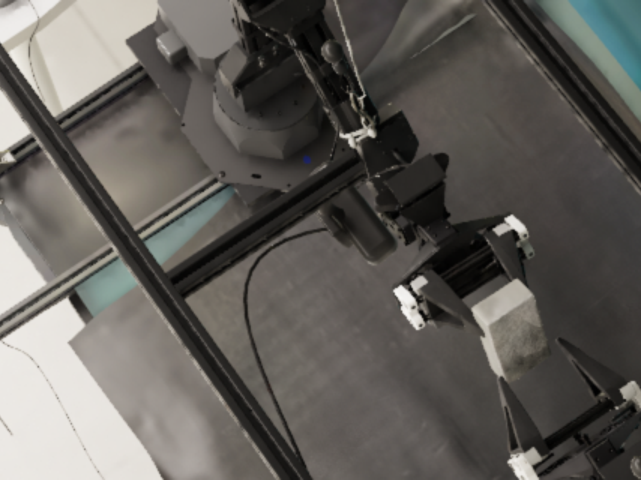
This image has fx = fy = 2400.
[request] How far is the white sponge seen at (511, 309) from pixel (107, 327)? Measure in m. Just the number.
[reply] 0.59
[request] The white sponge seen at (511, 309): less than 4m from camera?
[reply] Yes.
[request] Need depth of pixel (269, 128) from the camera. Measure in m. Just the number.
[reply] 2.76
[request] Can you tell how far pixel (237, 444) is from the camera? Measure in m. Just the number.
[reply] 2.72
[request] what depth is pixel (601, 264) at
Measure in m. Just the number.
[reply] 2.78
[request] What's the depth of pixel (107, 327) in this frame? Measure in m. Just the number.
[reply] 2.78
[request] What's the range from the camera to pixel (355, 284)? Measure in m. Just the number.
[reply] 2.79
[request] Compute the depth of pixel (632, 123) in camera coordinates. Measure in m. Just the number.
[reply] 2.85
